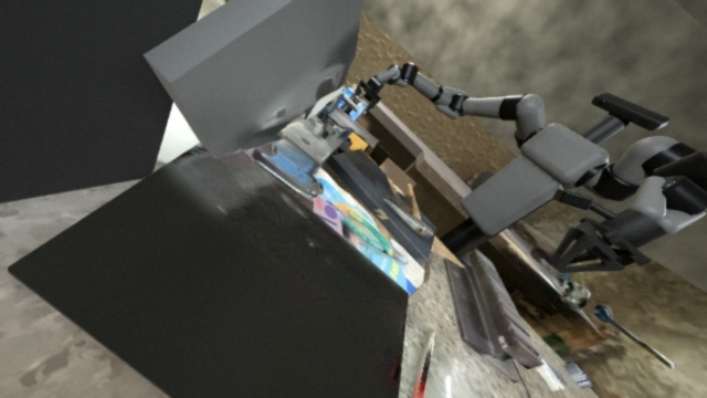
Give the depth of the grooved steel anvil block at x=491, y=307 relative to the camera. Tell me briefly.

Approximately 376 mm.

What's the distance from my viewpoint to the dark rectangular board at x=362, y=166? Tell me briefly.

Somewhere near 560 mm.

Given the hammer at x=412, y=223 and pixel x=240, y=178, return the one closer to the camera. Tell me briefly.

Closer: pixel x=240, y=178

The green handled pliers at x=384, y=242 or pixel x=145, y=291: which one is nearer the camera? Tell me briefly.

Pixel x=145, y=291.

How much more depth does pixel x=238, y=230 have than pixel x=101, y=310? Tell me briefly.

Looks like 92 mm.

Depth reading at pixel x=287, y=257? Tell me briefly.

About 236 mm from the camera.

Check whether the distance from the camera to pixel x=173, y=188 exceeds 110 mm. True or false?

True

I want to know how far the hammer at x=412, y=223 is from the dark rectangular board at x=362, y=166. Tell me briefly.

approx 191 mm

